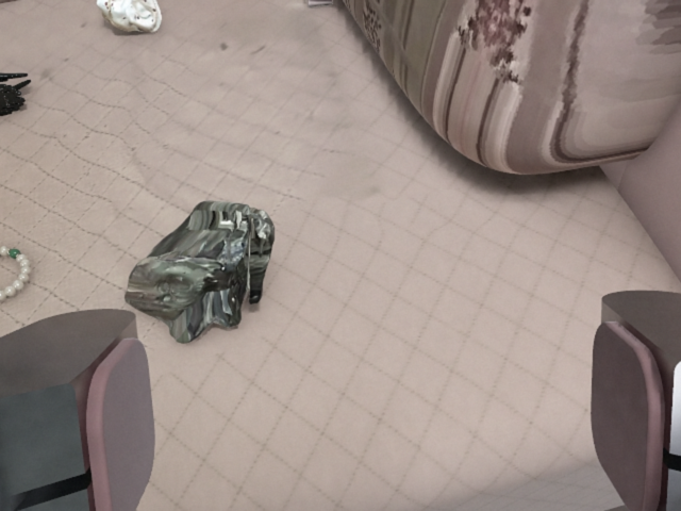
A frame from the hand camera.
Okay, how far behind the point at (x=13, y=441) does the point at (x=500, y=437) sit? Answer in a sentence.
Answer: With the point at (x=13, y=441) set to zero depth, the point at (x=500, y=437) sits at 39.1 centimeters.
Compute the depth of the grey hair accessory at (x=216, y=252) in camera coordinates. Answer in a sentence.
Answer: The camera sees the grey hair accessory at (x=216, y=252) at a depth of 50.6 centimeters.
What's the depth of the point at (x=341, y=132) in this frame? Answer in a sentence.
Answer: The camera is separated from the point at (x=341, y=132) by 68.5 centimeters.
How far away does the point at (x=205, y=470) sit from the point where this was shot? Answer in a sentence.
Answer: The point at (x=205, y=470) has a depth from the camera of 46.9 centimeters.
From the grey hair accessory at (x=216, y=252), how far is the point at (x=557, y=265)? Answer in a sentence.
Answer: The direct distance between the grey hair accessory at (x=216, y=252) and the point at (x=557, y=265) works out to 30.2 centimeters.
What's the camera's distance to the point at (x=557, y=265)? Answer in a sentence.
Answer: The estimated depth of the point at (x=557, y=265) from the camera is 56.9 centimeters.
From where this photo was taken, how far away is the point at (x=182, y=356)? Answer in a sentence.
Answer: The camera is separated from the point at (x=182, y=356) by 52.6 centimeters.
